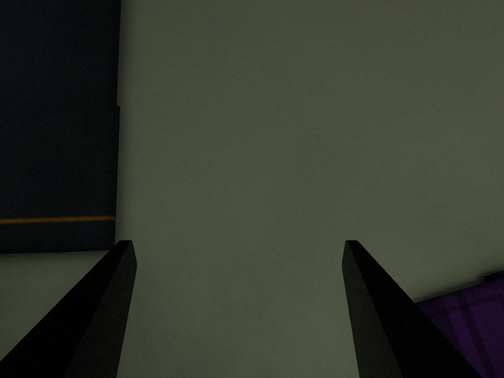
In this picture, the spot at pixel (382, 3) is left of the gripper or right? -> right
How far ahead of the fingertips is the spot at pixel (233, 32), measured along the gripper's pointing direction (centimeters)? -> roughly 22.0 centimeters
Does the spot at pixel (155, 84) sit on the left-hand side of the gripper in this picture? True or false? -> true
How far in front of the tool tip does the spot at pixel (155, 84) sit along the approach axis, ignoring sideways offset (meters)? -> roughly 0.185 meters
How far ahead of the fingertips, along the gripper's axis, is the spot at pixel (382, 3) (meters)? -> roughly 0.247 meters
